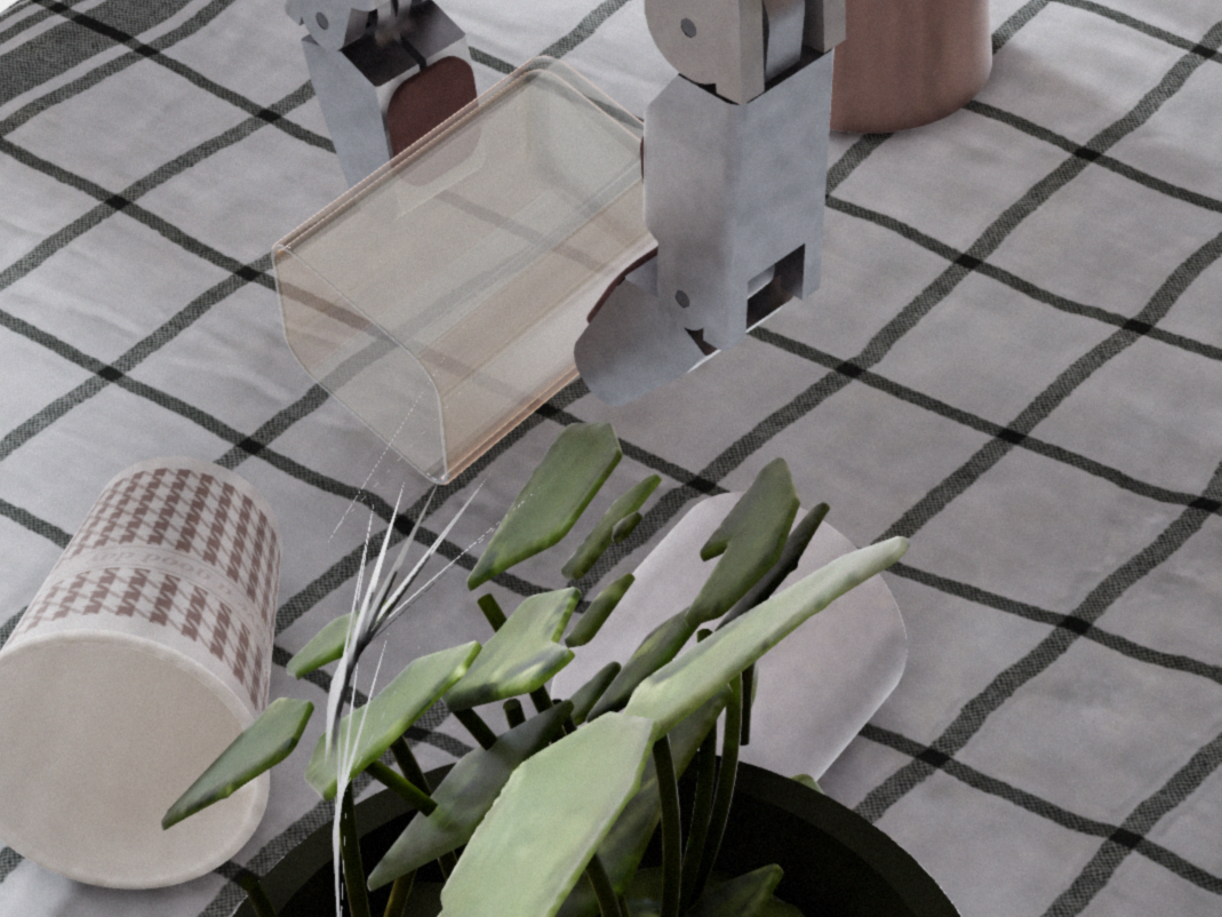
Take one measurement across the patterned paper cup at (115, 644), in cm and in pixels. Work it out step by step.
Actual size ≈ 10.7 cm
Endpoints: (103, 887), (125, 468)
Apparent size = √((125 − 103)² + (887 − 468)²) = 420 px
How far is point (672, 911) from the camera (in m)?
0.557
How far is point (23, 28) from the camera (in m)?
1.108
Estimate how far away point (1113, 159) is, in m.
1.029
